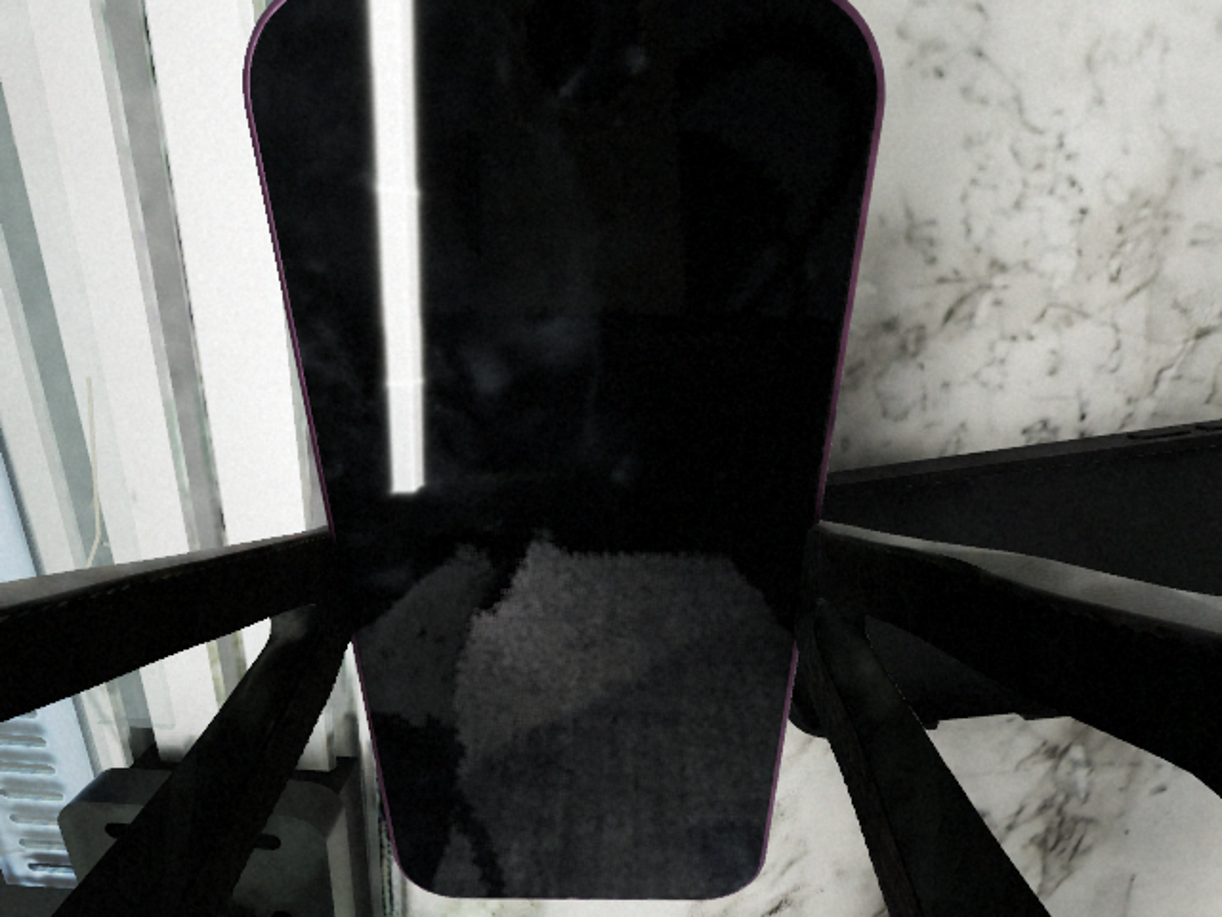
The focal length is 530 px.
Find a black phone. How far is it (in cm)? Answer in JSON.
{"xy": [598, 199], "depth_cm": 6.2}
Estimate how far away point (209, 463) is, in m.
0.137
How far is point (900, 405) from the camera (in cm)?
12.3
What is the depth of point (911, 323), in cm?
11.7
